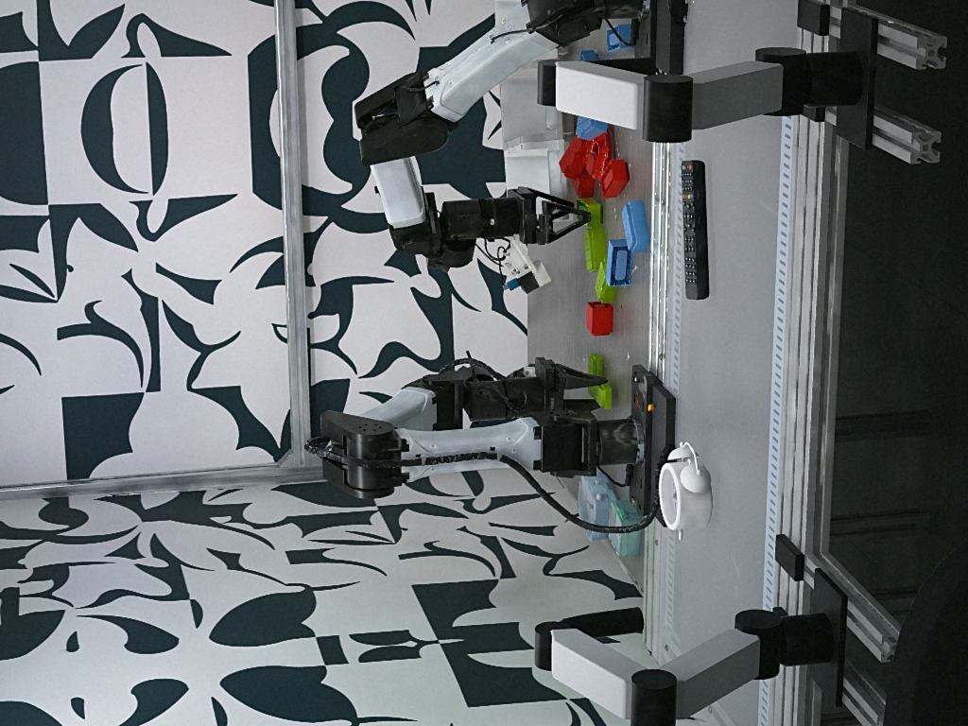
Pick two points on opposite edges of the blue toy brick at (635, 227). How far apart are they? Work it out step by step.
True span ≈ 7.1 cm
Edges: (631, 201), (640, 252)
Apparent span = √((640 − 631)² + (252 − 201)²) = 52 px
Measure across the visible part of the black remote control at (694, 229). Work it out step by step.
True span ≈ 17.1 cm
Edges: (692, 159), (697, 299)
Apparent span = √((697 − 692)² + (299 − 159)²) = 140 px
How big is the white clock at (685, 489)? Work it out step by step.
True span ≈ 11.1 cm
Edges: (681, 442), (689, 528)
Apparent span = √((689 − 681)² + (528 − 442)²) = 86 px
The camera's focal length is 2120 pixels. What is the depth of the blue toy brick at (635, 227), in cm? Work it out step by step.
Distance = focal length × true span / apparent span = 2120 × 7.1 / 52 = 289.5 cm
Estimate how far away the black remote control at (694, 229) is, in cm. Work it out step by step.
Distance = focal length × true span / apparent span = 2120 × 17.1 / 140 = 258.9 cm
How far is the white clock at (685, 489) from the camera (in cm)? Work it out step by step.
Distance = focal length × true span / apparent span = 2120 × 11.1 / 86 = 273.6 cm
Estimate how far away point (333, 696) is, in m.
2.860
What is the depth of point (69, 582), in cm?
322.1
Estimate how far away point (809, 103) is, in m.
2.092
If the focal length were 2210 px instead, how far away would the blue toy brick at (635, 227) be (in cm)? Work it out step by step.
Distance = focal length × true span / apparent span = 2210 × 7.1 / 52 = 301.8 cm
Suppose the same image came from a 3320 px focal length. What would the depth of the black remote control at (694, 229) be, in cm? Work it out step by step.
Distance = focal length × true span / apparent span = 3320 × 17.1 / 140 = 405.5 cm
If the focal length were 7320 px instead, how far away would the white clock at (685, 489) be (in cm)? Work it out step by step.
Distance = focal length × true span / apparent span = 7320 × 11.1 / 86 = 944.8 cm
